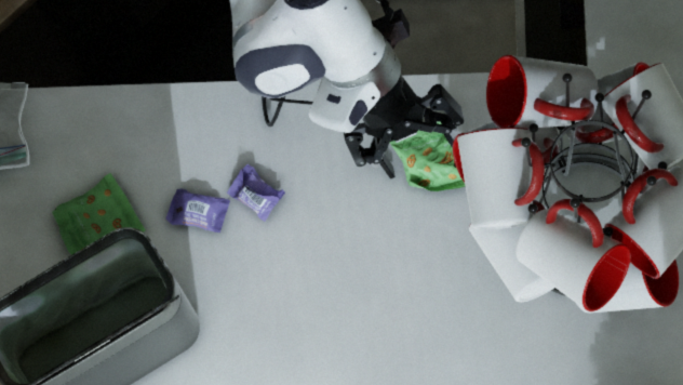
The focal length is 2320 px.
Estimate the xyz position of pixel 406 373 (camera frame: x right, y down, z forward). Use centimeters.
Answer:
(8.4, 23.2, 297.2)

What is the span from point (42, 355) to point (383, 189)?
492 mm

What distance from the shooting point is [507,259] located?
283.6cm

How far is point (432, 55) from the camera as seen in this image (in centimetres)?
325.6

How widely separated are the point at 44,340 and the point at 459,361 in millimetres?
538

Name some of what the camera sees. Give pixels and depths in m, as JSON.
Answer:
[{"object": "hanging mug", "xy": [599, 276], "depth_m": 2.755}, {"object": "bin", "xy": [119, 282], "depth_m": 2.983}, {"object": "purple sachet", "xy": [251, 188], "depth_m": 3.034}]

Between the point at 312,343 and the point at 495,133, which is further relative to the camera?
the point at 312,343

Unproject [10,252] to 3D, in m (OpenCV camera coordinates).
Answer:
(-0.436, 0.079, 3.056)

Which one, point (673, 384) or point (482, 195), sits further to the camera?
point (673, 384)

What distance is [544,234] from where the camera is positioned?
271.7cm

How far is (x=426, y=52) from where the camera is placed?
325.8 cm

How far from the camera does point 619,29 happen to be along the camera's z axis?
10.080 ft

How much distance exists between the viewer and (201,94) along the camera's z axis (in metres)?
3.094

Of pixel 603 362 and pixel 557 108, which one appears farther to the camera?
pixel 603 362

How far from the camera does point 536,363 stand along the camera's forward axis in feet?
9.720

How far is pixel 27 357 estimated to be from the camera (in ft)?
9.858

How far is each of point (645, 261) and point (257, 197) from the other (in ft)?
1.794

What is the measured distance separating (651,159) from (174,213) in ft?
2.168
